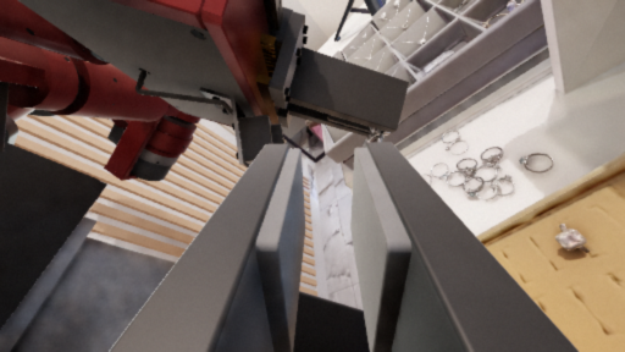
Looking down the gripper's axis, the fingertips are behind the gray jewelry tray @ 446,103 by 26 cm.
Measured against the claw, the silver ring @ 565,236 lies right.
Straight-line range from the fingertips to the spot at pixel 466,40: 34 cm.
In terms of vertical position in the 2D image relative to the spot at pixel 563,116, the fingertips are further down.
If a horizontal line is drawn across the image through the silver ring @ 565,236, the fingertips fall above it.
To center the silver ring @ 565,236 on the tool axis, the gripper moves 15 cm right and 6 cm down.
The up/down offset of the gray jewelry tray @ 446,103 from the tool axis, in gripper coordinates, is 2 cm down.
